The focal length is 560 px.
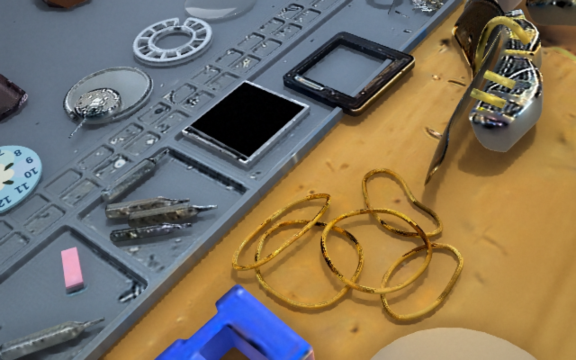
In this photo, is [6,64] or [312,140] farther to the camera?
[6,64]

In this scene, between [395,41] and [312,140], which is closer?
[312,140]

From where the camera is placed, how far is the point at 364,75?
0.732 feet

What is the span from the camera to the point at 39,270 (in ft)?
0.563

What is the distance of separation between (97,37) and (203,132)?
101 millimetres

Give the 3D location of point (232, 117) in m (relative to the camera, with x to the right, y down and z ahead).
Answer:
(-0.021, -0.023, 0.209)

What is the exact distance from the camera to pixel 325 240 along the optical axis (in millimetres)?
165

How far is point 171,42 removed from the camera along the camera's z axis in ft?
0.841

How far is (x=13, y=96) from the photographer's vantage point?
236 mm

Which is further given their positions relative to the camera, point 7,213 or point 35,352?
point 7,213

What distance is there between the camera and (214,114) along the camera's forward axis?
0.211m

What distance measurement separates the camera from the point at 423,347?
0.440 ft

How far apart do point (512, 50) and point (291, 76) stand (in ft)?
0.270

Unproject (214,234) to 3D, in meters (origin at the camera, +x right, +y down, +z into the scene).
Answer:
(-0.023, 0.017, 0.172)

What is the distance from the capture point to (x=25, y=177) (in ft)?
0.650

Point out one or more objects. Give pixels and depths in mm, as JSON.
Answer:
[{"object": "watch movement", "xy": [87, 109], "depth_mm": 218}, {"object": "white plastic ring holder", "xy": [141, 58], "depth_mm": 244}, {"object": "black screen", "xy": [264, 115], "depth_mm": 207}]

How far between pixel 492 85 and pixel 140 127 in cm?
12.9
